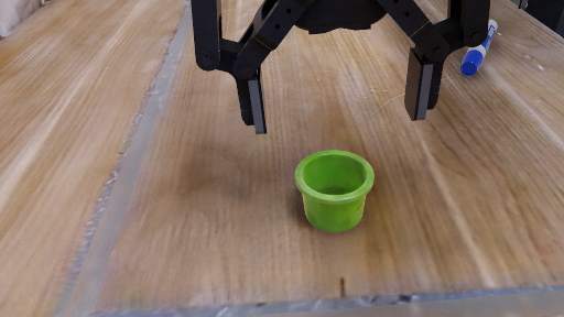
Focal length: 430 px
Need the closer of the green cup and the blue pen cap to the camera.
green cup

